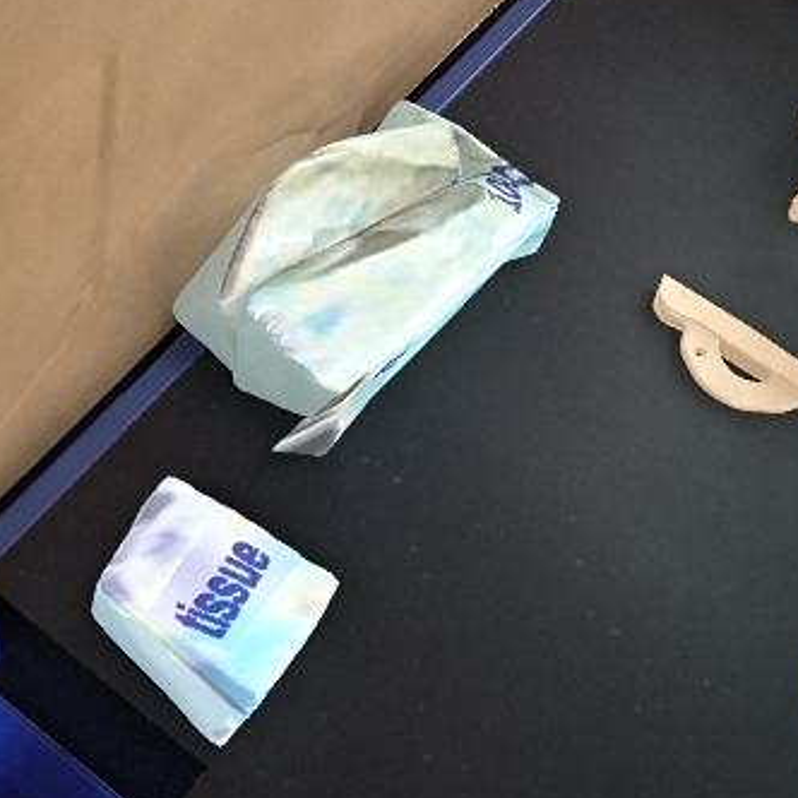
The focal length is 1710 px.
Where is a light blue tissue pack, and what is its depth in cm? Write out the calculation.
Location: (289, 289)
Edge pixels: (233, 380), (480, 142)
Size in the image = √((480 - 233)² + (380 - 142)²) = 343 px
True size ≈ 11.5 cm
Distance from the camera = focal length × true size / size in the image = 1710 × 11.5 / 343 = 57.3 cm
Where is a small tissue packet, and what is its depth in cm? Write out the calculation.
Location: (260, 604)
Edge pixels: (115, 555), (285, 667)
Size in the image = √((285 - 115)² + (667 - 555)²) = 204 px
True size ≈ 6.1 cm
Distance from the camera = focal length × true size / size in the image = 1710 × 6.1 / 204 = 51.1 cm
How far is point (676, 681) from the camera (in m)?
0.51
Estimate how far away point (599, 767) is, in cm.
49.7
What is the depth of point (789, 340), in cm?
58.2
